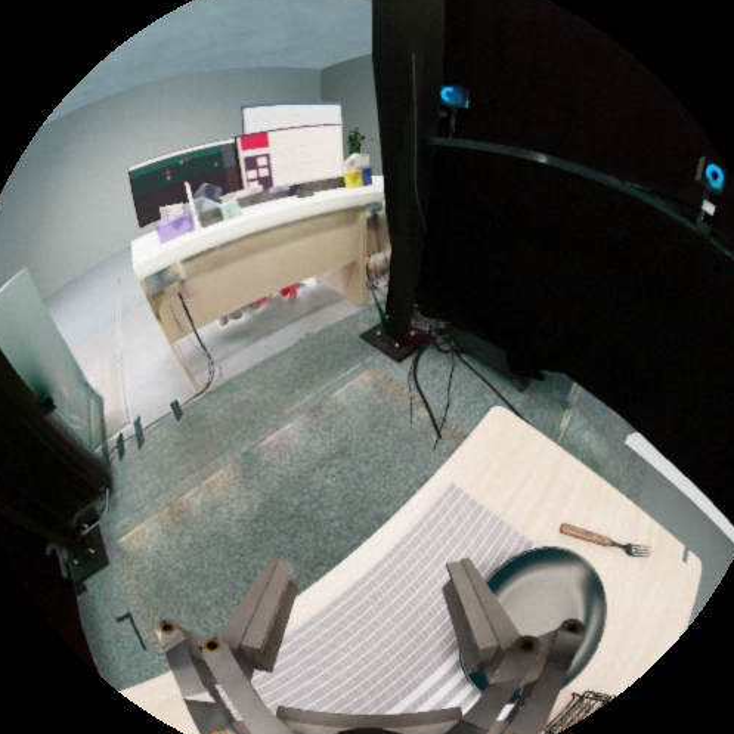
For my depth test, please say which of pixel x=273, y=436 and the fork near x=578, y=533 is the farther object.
Pixel x=273, y=436.

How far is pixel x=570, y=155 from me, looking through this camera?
24.5 in.

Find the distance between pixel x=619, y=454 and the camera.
39.6 in.

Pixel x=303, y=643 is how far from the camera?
7.8 in.

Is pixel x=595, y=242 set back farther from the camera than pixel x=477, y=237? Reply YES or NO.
NO.

